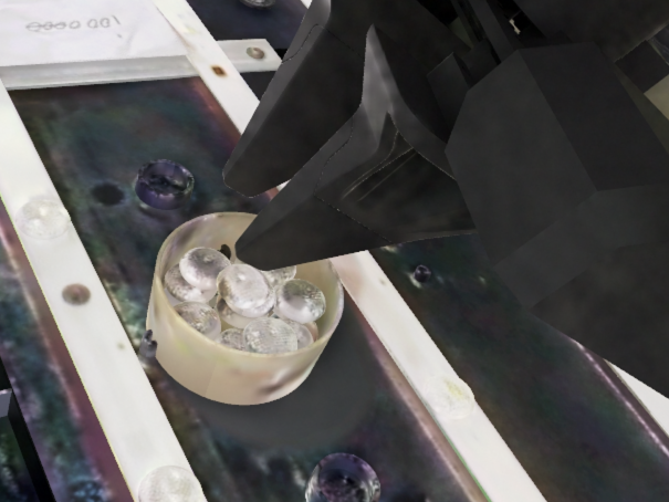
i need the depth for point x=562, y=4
0.173 m
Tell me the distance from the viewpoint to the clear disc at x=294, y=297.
0.262 m
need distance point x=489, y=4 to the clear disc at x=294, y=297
0.115 m
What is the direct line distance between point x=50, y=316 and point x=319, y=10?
0.115 m
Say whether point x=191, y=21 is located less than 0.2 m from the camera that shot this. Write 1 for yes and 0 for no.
0
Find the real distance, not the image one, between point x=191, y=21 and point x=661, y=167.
0.283 m
